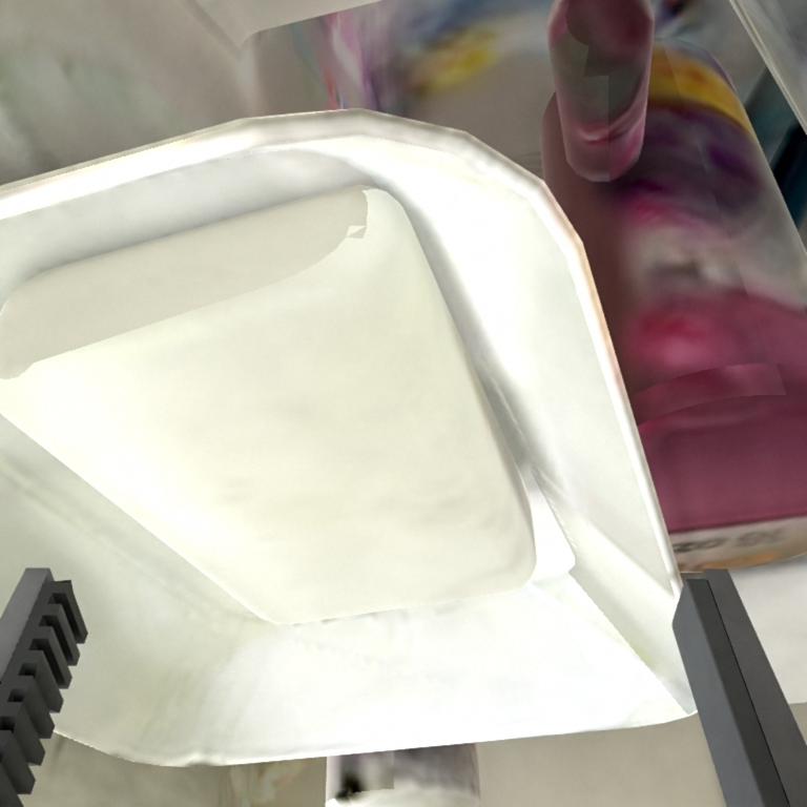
fingers to the point at (344, 745) forward along the approach axis = 7 cm.
left or right from the jaws to the point at (591, 350) = Right.
the point at (595, 12) side-to-side offset from the fingertips = Right: 4 cm.
the point at (595, 12) camera distance = 18 cm.
